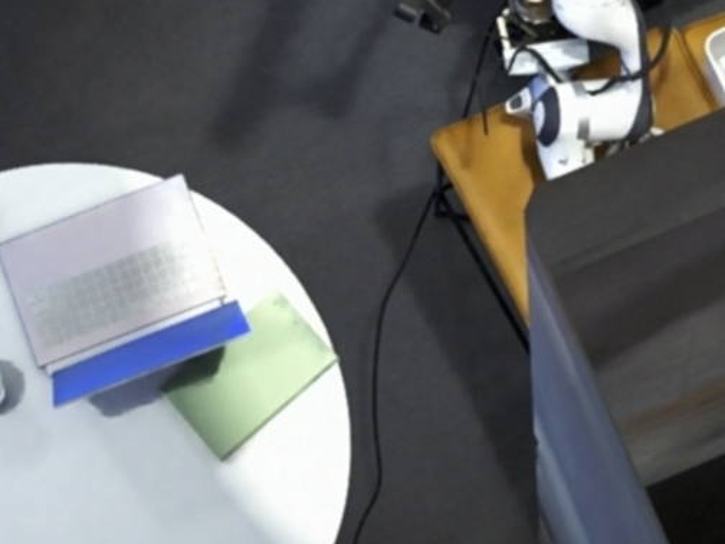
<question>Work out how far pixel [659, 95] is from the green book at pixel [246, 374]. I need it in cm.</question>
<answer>90 cm</answer>
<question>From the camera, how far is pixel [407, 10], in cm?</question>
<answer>398 cm</answer>
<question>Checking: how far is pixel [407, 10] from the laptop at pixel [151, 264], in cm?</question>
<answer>59 cm</answer>
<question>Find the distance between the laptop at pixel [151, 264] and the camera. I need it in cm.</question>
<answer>423 cm</answer>
